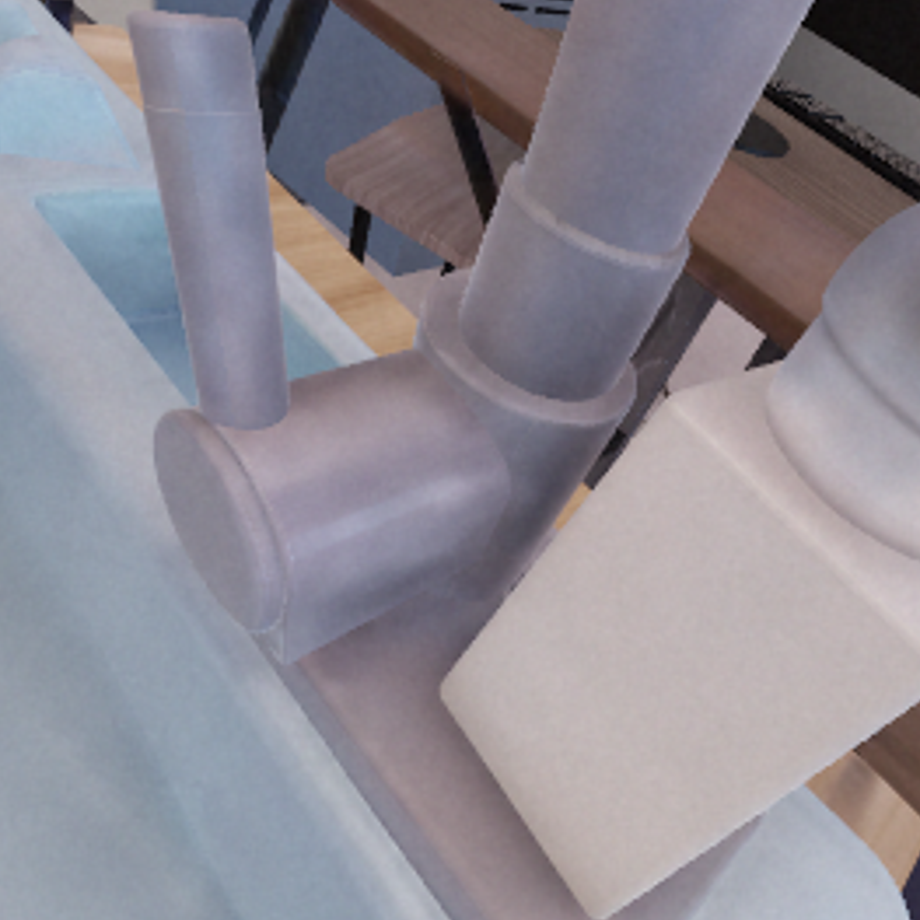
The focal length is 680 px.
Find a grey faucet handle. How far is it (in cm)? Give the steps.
Location: (225, 243)
Edge pixels: (196, 14), (234, 619)
Apparent size = sqrt((234 - 196)^2 + (619 - 14)^2) = 606 px
Real size ≈ 5.4 cm
Distance = focal length * real size / apparent size = 680 * 5.4 / 606 = 6.1 cm
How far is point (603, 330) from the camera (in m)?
0.07
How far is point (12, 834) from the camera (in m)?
0.12
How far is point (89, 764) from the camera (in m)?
0.13
